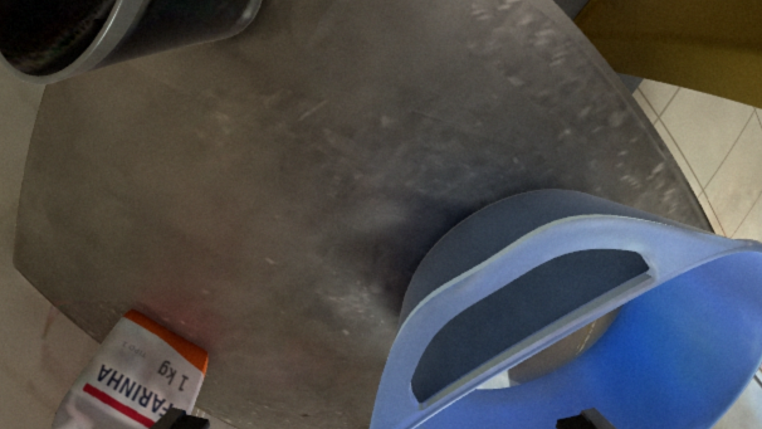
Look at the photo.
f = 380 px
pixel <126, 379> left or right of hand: Left.
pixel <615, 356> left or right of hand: Right.
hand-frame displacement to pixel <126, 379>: Left 9 in, down 5 in, forward 6 in.
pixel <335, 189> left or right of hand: Left.
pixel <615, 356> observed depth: 12 in.
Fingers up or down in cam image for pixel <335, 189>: Up.
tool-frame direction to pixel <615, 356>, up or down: Down.
